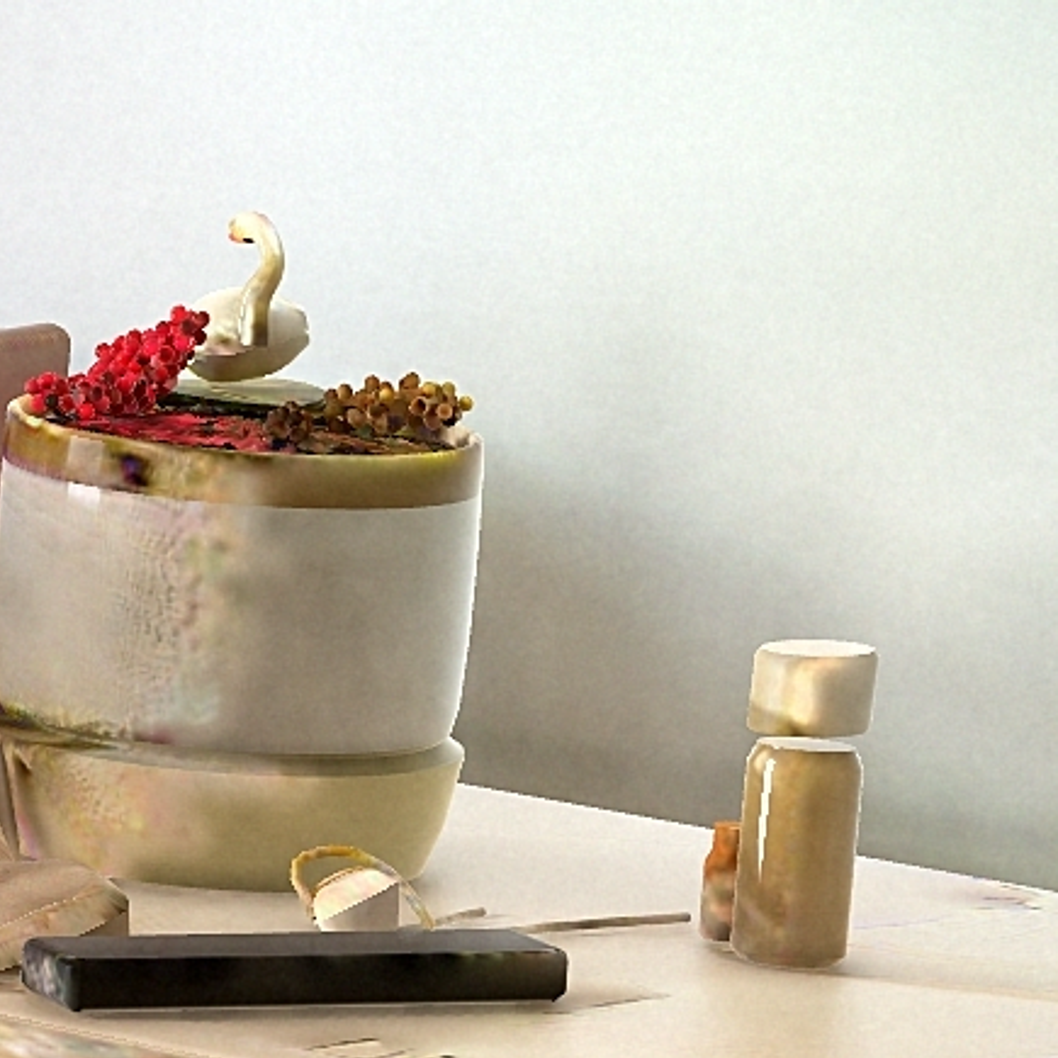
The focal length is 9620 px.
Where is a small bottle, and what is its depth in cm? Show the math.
Location: (779, 781)
Endpoints: (739, 846), (855, 857)
Span in pixels = √((855 − 739)² + (857 − 846)²) = 117 px
True span ≈ 3.3 cm
Distance = focal length × true span ÷ span in pixels = 9620 × 3.3 ÷ 117 = 271.3 cm
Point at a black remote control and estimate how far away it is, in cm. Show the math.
Location: (404, 957)
Endpoints: (20, 975), (568, 965)
Span in pixels = √((568 − 20)² + (975 − 965)²) = 548 px
True span ≈ 15.6 cm
Distance = focal length × true span ÷ span in pixels = 9620 × 15.6 ÷ 548 = 273.9 cm
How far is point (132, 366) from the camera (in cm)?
276.3
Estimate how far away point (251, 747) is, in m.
2.75
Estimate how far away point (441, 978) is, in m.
2.61
